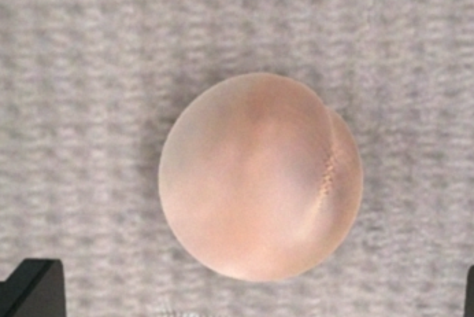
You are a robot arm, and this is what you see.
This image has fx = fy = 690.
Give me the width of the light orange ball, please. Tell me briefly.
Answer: Looks like 5.9 centimeters.
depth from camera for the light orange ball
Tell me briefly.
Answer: Close to 18.2 centimeters.
